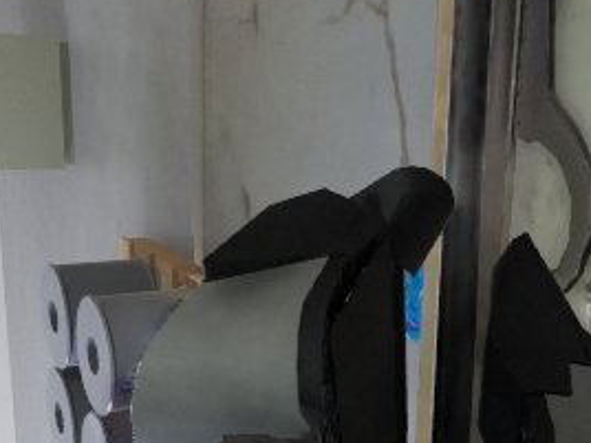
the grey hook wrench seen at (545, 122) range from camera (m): 0.563
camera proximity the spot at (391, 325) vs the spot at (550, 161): spot at (391, 325)
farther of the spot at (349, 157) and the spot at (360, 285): spot at (349, 157)
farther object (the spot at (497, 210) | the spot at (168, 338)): spot at (497, 210)
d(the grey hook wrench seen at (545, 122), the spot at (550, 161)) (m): 0.028
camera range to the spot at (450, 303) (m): 0.118
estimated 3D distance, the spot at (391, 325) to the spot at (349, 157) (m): 1.990
